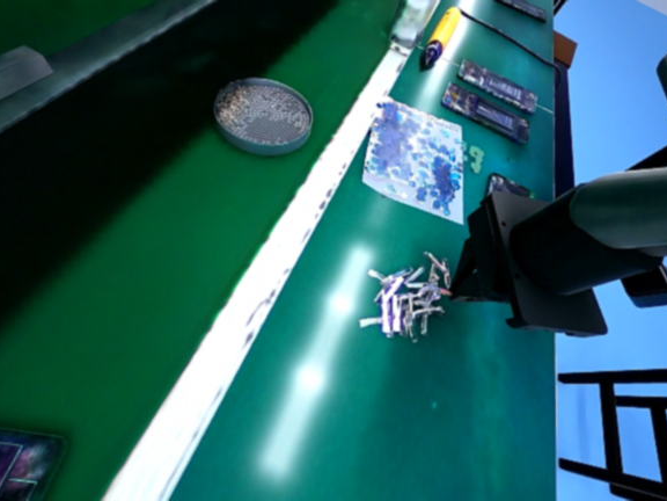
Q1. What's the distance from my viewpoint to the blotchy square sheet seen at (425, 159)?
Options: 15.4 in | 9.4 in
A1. 15.4 in

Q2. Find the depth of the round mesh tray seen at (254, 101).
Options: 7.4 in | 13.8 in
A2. 13.8 in

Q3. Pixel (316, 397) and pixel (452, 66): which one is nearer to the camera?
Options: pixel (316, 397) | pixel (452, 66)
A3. pixel (316, 397)

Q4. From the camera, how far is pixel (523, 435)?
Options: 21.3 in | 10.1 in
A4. 10.1 in

